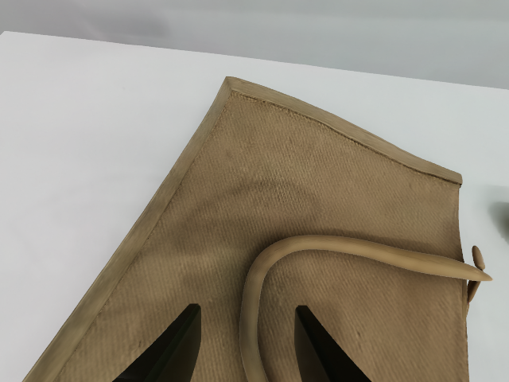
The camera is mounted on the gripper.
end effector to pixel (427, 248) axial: 5.4 cm
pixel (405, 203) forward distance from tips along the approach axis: 7.4 cm
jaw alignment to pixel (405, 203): right by 14.7 cm and up by 5.0 cm
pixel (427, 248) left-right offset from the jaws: right by 14.9 cm
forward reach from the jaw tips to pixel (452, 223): 6.5 cm
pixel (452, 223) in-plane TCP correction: right by 18.2 cm and up by 3.3 cm
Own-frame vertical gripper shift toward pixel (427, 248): up
